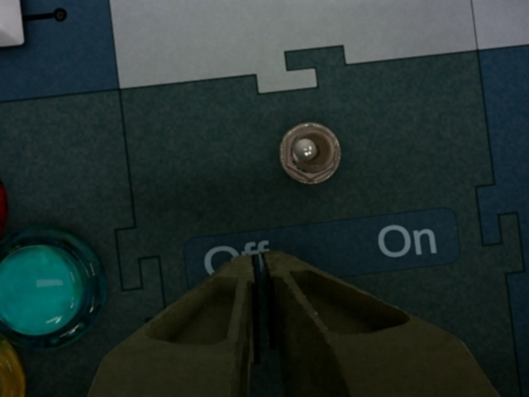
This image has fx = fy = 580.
- can u tell if point (x=178, y=252) is left or right of gripper
- Left!
- What is the projected distance from the fingertips to point (x=320, y=113) along the approach direction? No need to be exact.
- 0.03 metres more.
- Does point (x=320, y=113) appear on the right-hand side relative to the gripper?
- Yes
- can u tell if point (x=52, y=176) is left or right of gripper
- Should be left.
